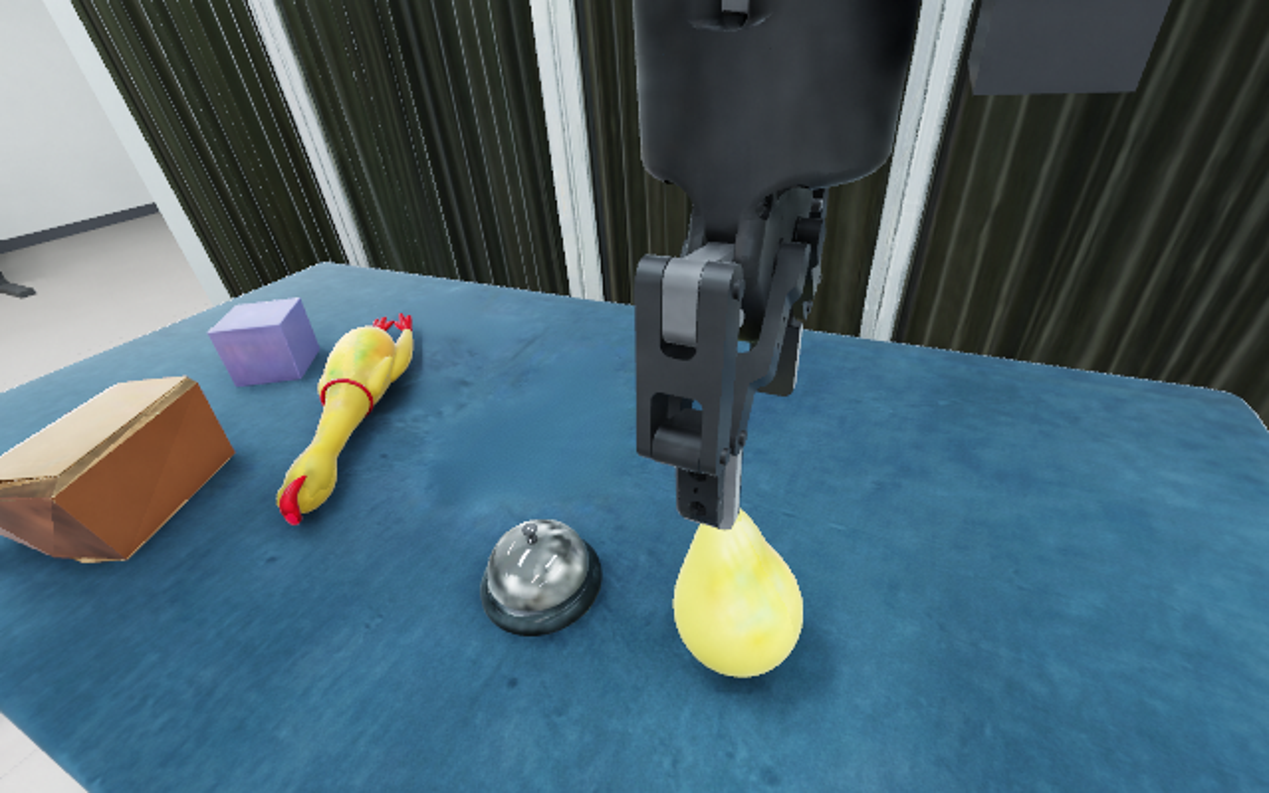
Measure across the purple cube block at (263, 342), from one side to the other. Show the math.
Actual size ~ 9.2 cm
Edges: (259, 303), (268, 382)
Size in the image = sqrt((268 - 259)**2 + (382 - 303)**2) = 80 px
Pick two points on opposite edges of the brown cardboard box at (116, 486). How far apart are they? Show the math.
Actual size ~ 11.3 cm
Edges: (70, 412), (148, 537)
Size in the image = sqrt((148 - 70)**2 + (537 - 412)**2) = 147 px
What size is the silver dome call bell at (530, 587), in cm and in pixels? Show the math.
Actual size ~ 7.3 cm
Edges: (494, 624), (580, 538)
Size in the image = sqrt((580 - 494)**2 + (624 - 538)**2) = 122 px
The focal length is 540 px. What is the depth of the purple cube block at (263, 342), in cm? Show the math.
Depth = focal length * actual size / size in the image = 540 * 9.2 / 80 = 62.1 cm
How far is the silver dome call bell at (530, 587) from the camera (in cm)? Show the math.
Depth = focal length * actual size / size in the image = 540 * 7.3 / 122 = 32.3 cm
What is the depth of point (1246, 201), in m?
0.475
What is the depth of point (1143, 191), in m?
0.519
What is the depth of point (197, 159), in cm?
116.7
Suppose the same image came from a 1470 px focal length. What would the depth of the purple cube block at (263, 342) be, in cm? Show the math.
Depth = focal length * actual size / size in the image = 1470 * 9.2 / 80 = 169.0 cm
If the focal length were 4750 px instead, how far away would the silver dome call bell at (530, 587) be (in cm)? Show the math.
Depth = focal length * actual size / size in the image = 4750 * 7.3 / 122 = 284.2 cm
